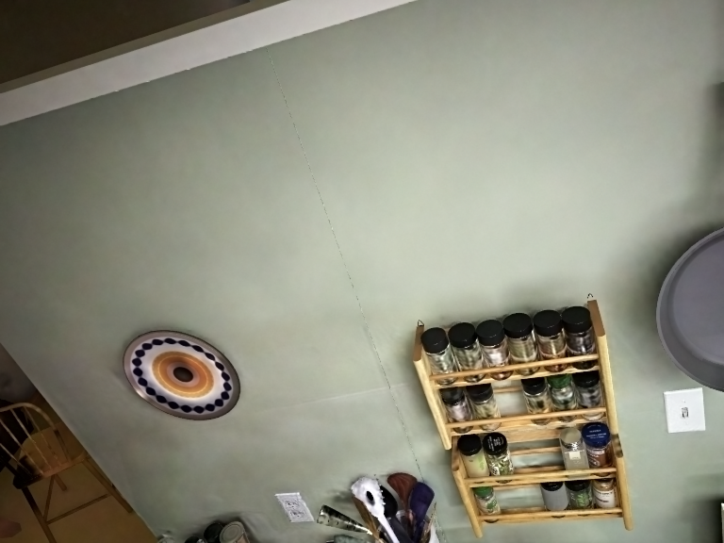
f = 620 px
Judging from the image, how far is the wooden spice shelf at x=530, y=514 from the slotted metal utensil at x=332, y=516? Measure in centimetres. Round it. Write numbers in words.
forty-six centimetres

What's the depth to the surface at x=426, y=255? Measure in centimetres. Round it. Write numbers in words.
one hundred seven centimetres

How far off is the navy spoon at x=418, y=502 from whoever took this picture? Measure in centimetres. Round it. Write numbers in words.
one hundred forty-four centimetres

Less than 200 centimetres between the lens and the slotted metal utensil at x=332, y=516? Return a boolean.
true

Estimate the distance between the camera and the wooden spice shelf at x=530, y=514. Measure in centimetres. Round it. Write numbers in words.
one hundred thirty centimetres

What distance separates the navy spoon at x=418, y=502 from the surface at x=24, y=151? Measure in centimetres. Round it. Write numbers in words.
one hundred ten centimetres

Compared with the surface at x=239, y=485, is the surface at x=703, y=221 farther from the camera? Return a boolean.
false

